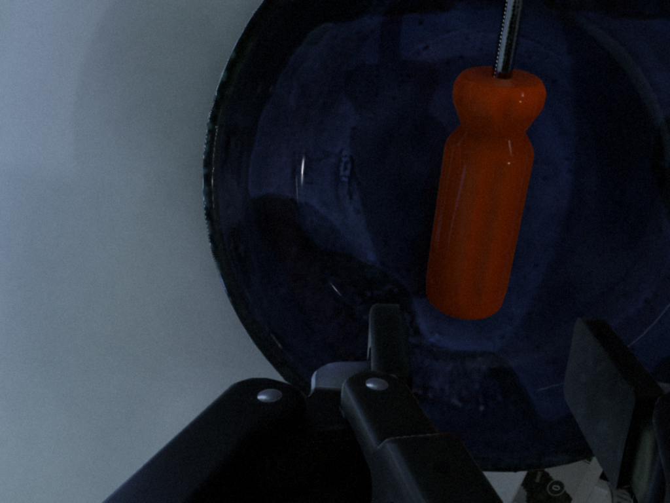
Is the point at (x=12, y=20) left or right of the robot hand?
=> left
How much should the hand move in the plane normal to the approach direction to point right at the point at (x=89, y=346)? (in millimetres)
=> left 151, then down 61
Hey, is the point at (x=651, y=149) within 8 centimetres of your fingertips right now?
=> No.
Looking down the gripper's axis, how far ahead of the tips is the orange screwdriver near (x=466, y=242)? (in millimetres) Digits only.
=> 72
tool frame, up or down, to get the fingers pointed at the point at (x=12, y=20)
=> up
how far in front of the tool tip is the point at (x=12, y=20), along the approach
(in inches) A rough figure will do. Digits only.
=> 5
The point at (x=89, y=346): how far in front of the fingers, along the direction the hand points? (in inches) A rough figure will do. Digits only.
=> 5
